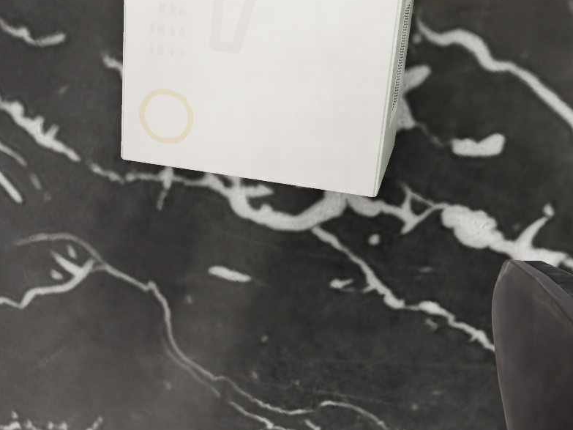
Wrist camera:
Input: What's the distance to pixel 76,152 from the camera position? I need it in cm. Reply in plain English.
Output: The picture puts pixel 76,152 at a depth of 22.7 cm.
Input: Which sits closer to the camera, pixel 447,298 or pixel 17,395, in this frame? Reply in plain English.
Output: When pixel 447,298 and pixel 17,395 are compared by distance to the camera, the closer is pixel 447,298.
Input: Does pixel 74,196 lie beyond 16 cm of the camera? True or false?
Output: True
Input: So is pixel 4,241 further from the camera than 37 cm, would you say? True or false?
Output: False
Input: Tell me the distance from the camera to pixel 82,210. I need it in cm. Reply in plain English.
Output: Pixel 82,210 is at a depth of 23.2 cm.
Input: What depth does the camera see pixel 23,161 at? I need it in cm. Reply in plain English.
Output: In this image, the depth of pixel 23,161 is roughly 23.1 cm.
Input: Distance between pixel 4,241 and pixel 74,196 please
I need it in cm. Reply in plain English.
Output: Straight-line distance, pixel 4,241 to pixel 74,196: 2.5 cm.
